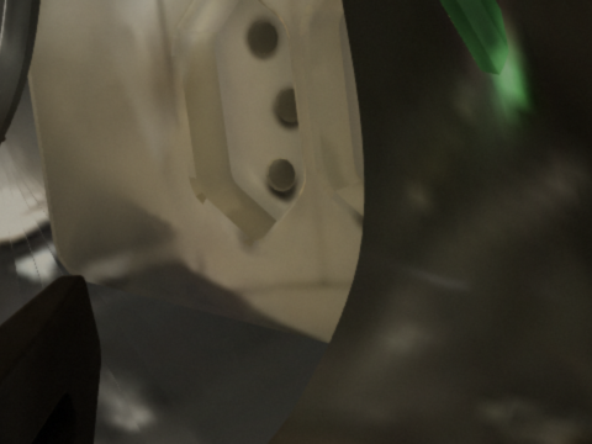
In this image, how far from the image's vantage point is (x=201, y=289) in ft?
0.41

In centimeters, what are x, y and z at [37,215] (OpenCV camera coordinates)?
(-5.0, -0.1, 18.1)

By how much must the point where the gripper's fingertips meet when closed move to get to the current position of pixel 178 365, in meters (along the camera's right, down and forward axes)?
(-0.022, 0.016, 0.052)

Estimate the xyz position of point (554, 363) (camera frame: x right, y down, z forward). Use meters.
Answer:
(0.017, 0.009, 0.061)

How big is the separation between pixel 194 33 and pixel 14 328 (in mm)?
47

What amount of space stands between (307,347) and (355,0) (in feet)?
0.37

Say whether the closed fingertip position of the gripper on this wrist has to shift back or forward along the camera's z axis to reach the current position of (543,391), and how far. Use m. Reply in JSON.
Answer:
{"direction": "back", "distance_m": 0.055}

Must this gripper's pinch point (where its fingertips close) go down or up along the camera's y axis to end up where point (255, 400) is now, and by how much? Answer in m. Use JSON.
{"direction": "down", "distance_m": 0.022}

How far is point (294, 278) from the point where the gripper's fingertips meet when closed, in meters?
0.003

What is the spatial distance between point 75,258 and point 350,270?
0.150 feet

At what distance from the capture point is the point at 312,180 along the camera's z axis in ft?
0.37

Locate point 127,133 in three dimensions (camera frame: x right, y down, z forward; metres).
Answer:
(-0.023, -0.012, 0.127)

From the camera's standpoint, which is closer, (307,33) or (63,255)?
(307,33)

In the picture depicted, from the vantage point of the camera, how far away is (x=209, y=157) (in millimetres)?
126

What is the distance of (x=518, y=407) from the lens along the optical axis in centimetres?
6.4

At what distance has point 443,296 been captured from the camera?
58 millimetres

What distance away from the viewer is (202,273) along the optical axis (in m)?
0.12

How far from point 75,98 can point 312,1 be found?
0.132ft

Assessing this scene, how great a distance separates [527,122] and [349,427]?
0.96 inches

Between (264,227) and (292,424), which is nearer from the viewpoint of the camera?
(292,424)

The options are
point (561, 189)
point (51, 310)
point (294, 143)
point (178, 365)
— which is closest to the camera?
point (561, 189)

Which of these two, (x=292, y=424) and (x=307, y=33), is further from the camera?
(x=307, y=33)

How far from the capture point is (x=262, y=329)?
16.9cm

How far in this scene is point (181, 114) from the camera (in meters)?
0.12

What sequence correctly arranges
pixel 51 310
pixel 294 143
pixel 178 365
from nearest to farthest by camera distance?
pixel 51 310 < pixel 294 143 < pixel 178 365

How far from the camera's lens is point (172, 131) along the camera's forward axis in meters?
0.12
